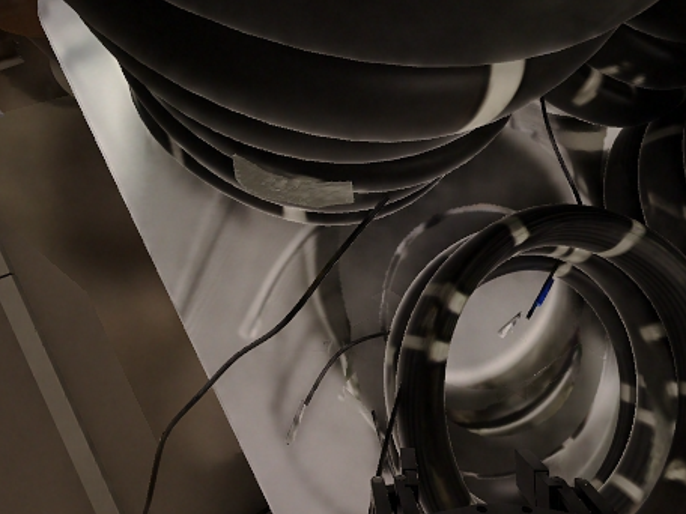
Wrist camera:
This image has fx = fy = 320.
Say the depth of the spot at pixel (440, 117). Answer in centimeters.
11.6
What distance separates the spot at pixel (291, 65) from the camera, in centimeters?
10.1
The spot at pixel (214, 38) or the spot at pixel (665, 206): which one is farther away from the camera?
spot at pixel (665, 206)
